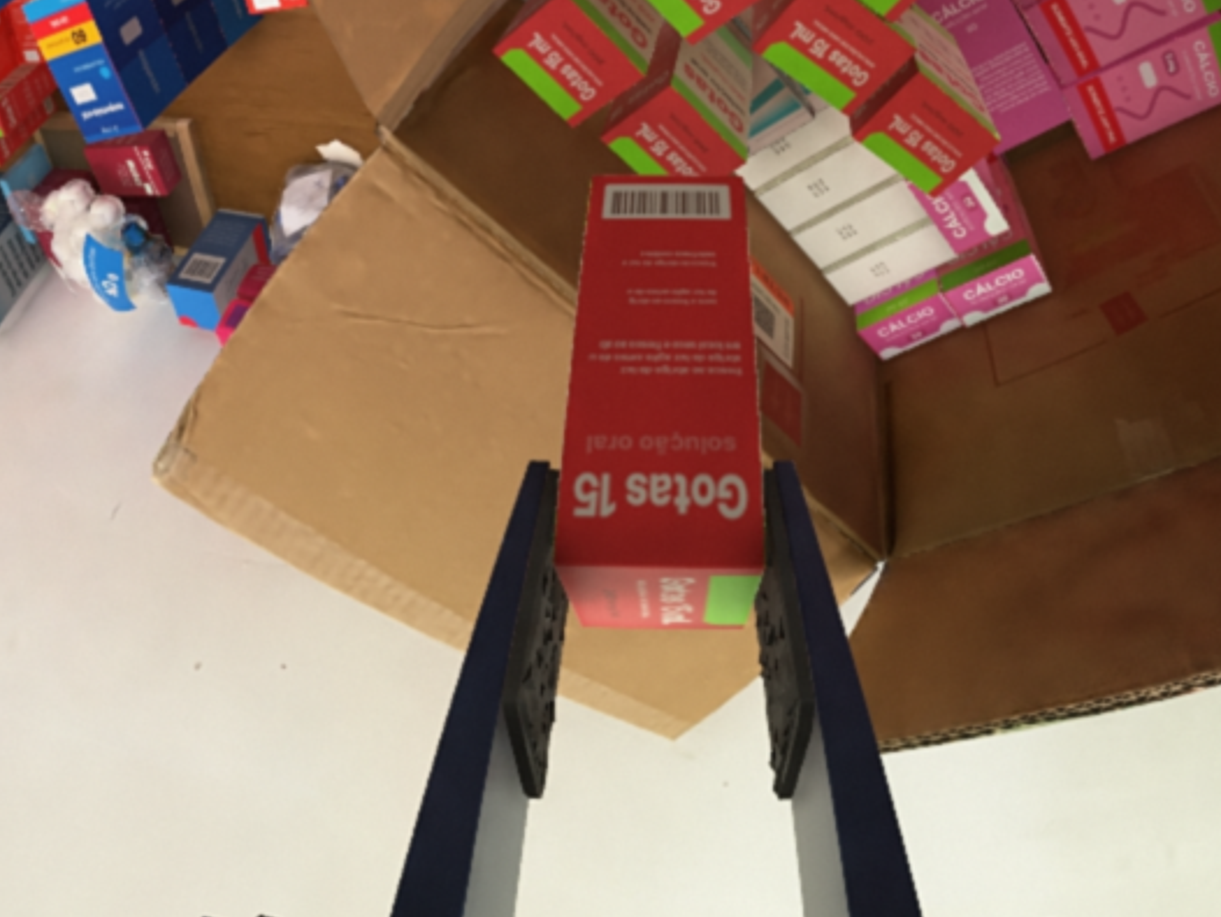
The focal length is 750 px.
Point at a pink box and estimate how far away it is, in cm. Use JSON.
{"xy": [908, 319], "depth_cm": 42.2}
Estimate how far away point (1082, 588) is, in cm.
26.0
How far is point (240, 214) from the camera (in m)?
0.585
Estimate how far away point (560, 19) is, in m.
0.207
